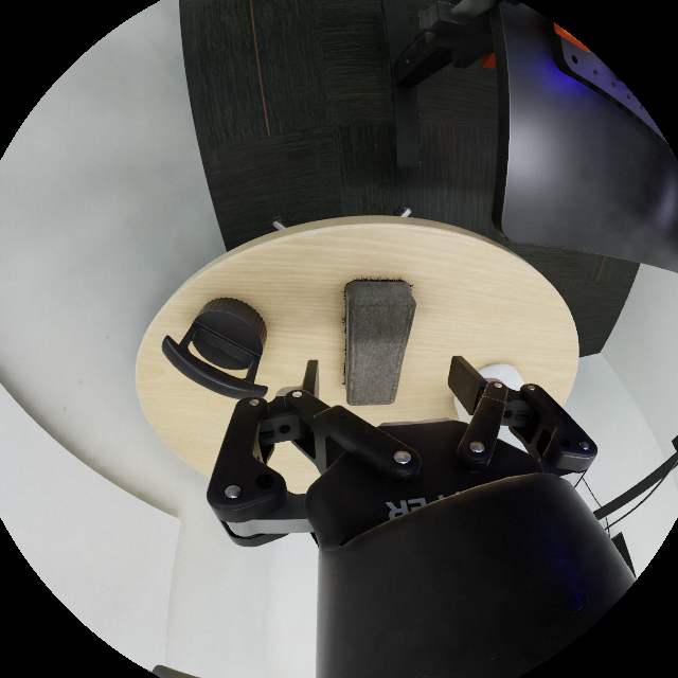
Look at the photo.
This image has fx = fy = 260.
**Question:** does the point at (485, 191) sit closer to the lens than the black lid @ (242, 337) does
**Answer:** nope

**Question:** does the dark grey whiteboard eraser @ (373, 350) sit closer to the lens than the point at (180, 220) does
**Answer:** yep

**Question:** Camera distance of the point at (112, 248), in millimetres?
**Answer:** about 330 mm

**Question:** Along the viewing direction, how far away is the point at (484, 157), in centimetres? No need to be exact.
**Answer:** about 64 cm

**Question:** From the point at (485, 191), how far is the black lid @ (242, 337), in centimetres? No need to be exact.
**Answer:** about 93 cm

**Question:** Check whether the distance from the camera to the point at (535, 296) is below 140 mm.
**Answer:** nope

